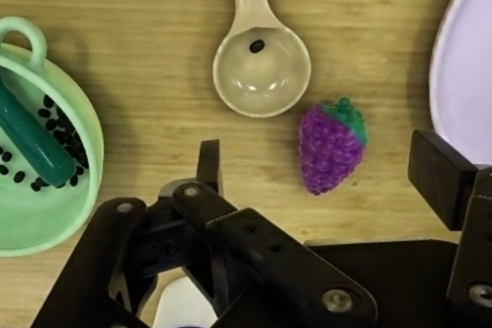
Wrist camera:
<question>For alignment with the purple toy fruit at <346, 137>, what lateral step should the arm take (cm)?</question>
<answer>4.3 centimetres right</answer>
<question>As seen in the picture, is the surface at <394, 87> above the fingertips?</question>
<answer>yep</answer>
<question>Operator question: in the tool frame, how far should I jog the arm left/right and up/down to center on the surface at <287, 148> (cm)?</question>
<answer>1.1 centimetres right / 6.7 centimetres down</answer>
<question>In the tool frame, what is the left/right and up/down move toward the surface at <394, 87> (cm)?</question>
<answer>8.7 centimetres right / 1.6 centimetres down</answer>
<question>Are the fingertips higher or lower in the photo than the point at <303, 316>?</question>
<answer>higher</answer>
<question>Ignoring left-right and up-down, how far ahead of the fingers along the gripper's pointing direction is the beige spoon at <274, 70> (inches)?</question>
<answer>around 5.4 inches</answer>
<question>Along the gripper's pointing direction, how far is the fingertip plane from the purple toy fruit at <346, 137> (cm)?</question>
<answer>around 9.8 centimetres</answer>
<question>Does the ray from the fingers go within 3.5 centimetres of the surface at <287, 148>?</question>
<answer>nope</answer>
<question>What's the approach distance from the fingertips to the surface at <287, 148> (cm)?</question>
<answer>around 14.2 centimetres</answer>
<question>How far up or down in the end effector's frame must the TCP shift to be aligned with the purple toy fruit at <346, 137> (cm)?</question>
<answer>3.8 centimetres down</answer>
